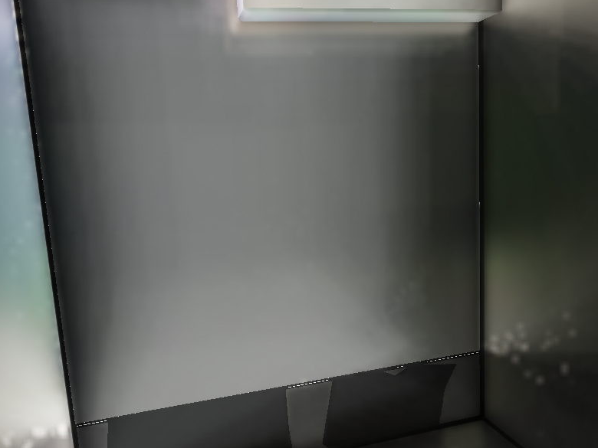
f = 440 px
the depth at the surface at <49, 158>?
[a] 165mm
[b] 241mm
a

Compute the depth difference, the surface at <303, 309> minus the surface at <83, 295>.
[a] 30mm
[b] 65mm
[c] 14mm
[d] 6mm
a

i need the depth for the surface at <161, 279>
[a] 96mm
[b] 354mm
[c] 50mm
[d] 184mm
d

Between the surface at <584, 13> and the surface at <373, 70>, which is nearer the lens?
[a] the surface at <373, 70>
[b] the surface at <584, 13>
b

